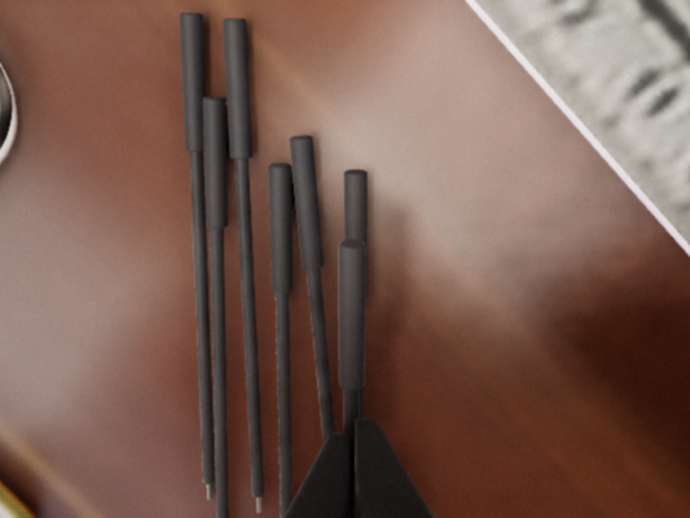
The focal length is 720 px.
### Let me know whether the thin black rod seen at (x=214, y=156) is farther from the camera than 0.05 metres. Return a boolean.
True

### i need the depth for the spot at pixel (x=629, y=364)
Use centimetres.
Maybe 11.3 centimetres.

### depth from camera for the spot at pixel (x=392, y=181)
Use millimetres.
It's about 116 millimetres away.

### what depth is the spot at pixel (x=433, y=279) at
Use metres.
It's 0.119 metres away.

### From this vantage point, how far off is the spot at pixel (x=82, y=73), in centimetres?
That's 12.7 centimetres.

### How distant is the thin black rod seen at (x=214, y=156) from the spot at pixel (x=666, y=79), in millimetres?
That's roughly 77 millimetres.

